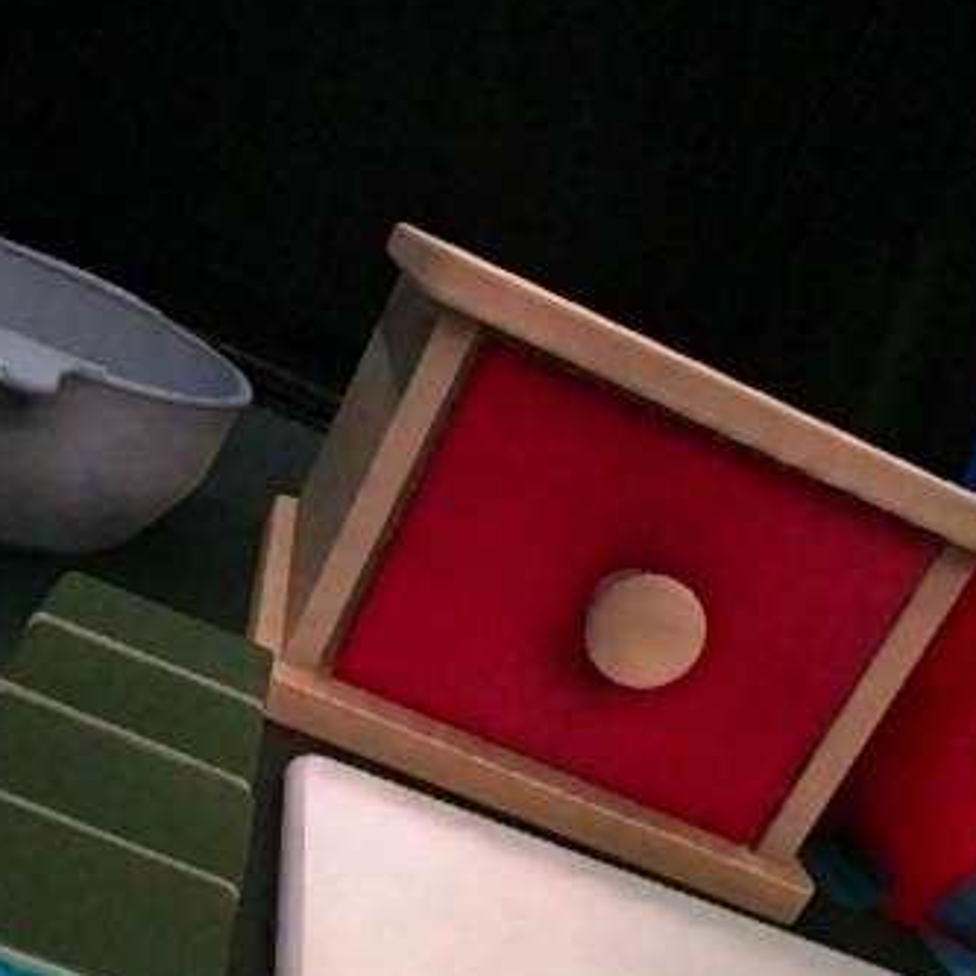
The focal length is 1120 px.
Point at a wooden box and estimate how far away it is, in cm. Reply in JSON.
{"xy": [710, 655], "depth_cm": 25.6}
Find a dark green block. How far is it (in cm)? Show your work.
Location: (230, 751)
Endpoints: (0, 665), (260, 738)
Apparent size = √((260 − 0)² + (738 − 665)²) = 270 px
Physical size ≈ 3.7 cm
Depth = focal length × physical size ÷ apparent size = 1120 × 3.7 ÷ 270 = 15.3 cm
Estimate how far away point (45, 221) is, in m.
0.55
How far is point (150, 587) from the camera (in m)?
0.29
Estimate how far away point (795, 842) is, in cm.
27.2
